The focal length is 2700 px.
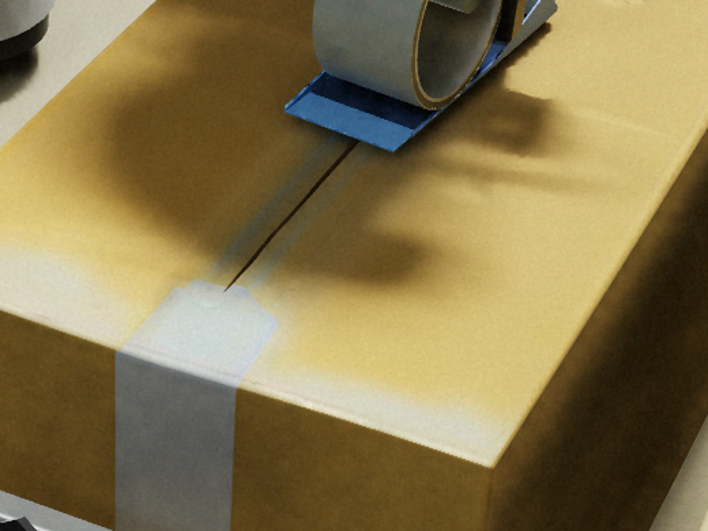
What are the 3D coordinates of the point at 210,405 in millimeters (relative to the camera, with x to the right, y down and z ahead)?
(-54, 52, 1012)

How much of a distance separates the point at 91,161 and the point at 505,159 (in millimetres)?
175

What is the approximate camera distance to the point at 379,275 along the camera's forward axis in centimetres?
106.7

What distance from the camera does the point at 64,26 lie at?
5.739 ft

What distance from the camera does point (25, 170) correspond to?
43.68 inches

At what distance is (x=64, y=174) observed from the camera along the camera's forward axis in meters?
1.110

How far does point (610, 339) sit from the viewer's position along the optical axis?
3.649ft

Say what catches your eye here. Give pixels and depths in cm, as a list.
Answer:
- tape dispenser (399,3): 111.0 cm

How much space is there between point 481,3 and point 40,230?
0.233m

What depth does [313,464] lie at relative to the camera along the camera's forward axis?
1007 millimetres

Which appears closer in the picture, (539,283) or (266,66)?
(539,283)

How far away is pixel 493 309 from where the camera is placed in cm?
105.1

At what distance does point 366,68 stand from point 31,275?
0.582 ft

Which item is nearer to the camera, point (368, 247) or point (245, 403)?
point (245, 403)

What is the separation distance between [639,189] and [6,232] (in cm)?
26.4

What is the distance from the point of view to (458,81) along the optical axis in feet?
3.846

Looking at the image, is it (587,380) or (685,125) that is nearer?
(587,380)

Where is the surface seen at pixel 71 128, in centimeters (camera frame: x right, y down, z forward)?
(-11.9, -5.8, 113.8)
